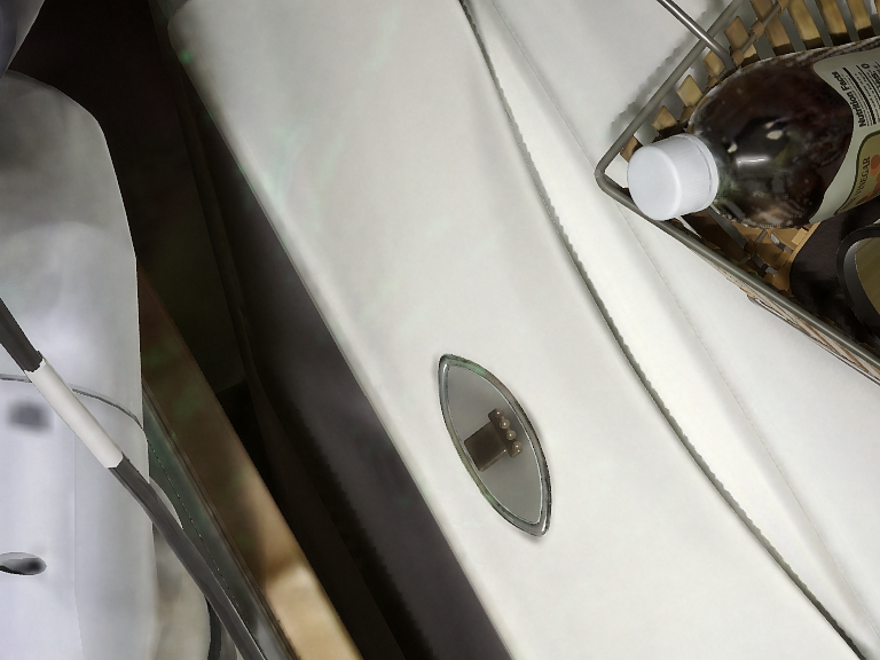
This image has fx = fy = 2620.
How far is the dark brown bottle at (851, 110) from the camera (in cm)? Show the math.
Physical size ≈ 6.2 cm
Edges: (832, 47), (878, 194)
Apparent size = sqrt((878 - 832)^2 + (194 - 47)^2) = 154 px
Depth = focal length * physical size / apparent size = 2620 * 6.2 / 154 = 105.5 cm
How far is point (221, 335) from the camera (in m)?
2.102
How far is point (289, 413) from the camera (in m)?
1.557
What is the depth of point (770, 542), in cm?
110.8
